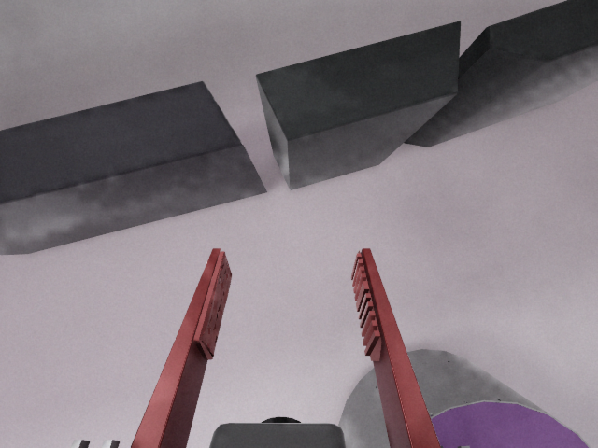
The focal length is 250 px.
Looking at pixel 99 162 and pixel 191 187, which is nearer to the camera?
pixel 99 162

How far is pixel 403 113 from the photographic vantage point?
46.1 centimetres

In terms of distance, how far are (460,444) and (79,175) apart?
88.4cm

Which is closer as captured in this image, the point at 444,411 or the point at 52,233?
the point at 444,411

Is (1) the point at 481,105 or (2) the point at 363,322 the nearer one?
(2) the point at 363,322

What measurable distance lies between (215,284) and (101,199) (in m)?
0.54

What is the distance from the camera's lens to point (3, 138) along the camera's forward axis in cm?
41.4

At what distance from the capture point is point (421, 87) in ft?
1.44

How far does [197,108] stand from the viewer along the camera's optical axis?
0.43 meters

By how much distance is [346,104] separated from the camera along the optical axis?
1.419 ft

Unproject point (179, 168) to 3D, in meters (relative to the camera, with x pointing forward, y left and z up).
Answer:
(0.456, 0.219, 0.102)

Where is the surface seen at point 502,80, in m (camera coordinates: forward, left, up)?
(0.515, -0.422, 0.298)

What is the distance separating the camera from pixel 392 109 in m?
0.44

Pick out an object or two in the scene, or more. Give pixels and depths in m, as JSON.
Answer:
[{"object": "dark grey box", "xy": [157, 142], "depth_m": 0.420}]

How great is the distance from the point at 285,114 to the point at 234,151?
11.2cm

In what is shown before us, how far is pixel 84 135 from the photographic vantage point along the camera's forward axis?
0.42 metres

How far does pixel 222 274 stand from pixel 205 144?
0.36 metres

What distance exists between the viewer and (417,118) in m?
0.51
